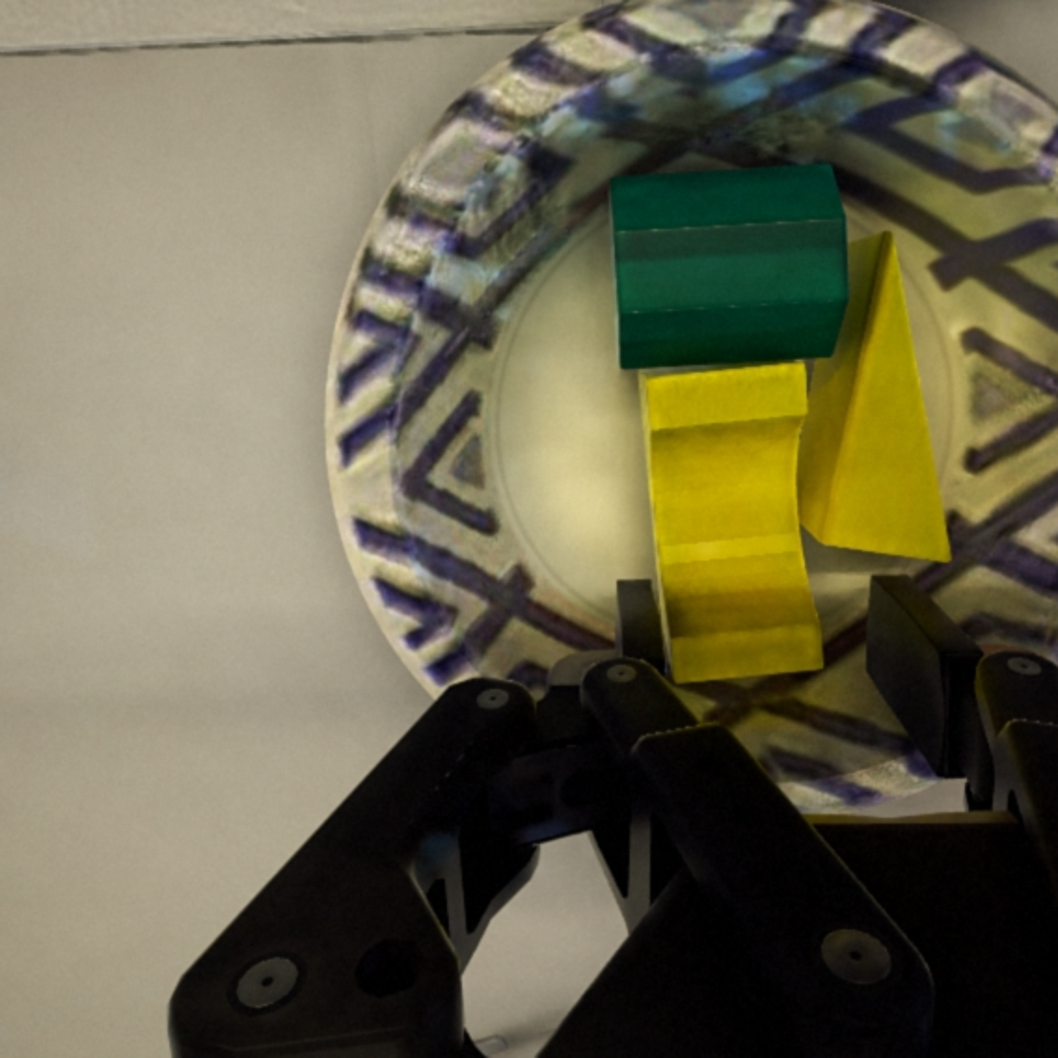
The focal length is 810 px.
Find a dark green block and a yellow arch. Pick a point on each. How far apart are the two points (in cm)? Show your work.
Dark green block: at (682, 252), depth ≈ 13.9 cm
Yellow arch: at (757, 570), depth ≈ 16.3 cm
Gap across the image ≈ 6.0 cm
Depth gap = 16.3 − 13.9 = 2.4 cm
Total distance = √(gap across the image² + depth gap²) = √(6.0² + 2.4²) = 6.5 cm
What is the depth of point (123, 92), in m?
0.169
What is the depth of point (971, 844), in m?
0.087
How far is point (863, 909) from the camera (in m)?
0.069
